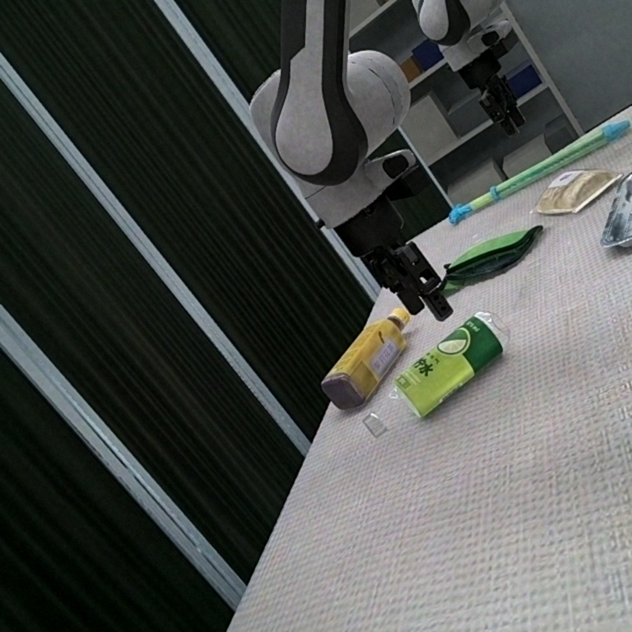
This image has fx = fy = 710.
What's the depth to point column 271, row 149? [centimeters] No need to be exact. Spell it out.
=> Eighty-one centimetres.
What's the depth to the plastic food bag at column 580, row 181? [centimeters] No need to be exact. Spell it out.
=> One hundred fifteen centimetres.
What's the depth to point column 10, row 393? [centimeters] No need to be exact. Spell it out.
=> One hundred five centimetres.
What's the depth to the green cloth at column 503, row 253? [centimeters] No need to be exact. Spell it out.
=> One hundred sixteen centimetres.
